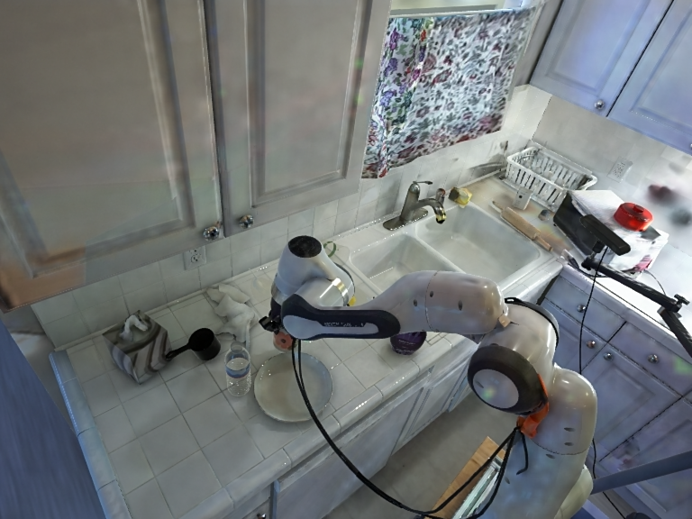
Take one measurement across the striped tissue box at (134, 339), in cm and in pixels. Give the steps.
Real size ≈ 16.9 cm
Edges: (120, 321), (158, 370)
Size in the image = √((158 - 120)² + (370 - 321)²) = 62 px
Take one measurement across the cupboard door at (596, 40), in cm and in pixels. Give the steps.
Real size ≈ 37.6 cm
Edges: (553, 21), (638, 59)
Size in the image = √((638 - 553)² + (59 - 21)²) = 93 px
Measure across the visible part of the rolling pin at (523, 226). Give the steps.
Real size ≈ 36.5 cm
Edges: (489, 201), (553, 249)
Size in the image = √((553 - 489)² + (249 - 201)²) = 80 px
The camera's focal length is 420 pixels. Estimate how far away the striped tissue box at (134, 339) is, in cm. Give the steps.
Distance = focal length × real size / size in the image = 420 × 16.9 / 62 = 114.5 cm
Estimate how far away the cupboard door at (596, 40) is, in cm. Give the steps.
Distance = focal length × real size / size in the image = 420 × 37.6 / 93 = 169.8 cm
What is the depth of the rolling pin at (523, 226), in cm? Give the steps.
Distance = focal length × real size / size in the image = 420 × 36.5 / 80 = 191.6 cm
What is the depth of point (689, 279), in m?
1.82
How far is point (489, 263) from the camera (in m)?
2.02
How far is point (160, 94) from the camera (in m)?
0.65
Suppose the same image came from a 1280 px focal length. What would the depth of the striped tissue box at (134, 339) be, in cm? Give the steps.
Distance = focal length × real size / size in the image = 1280 × 16.9 / 62 = 348.9 cm
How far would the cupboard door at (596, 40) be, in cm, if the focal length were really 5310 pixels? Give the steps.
Distance = focal length × real size / size in the image = 5310 × 37.6 / 93 = 2146.8 cm
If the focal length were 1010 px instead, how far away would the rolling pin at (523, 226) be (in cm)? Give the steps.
Distance = focal length × real size / size in the image = 1010 × 36.5 / 80 = 460.8 cm
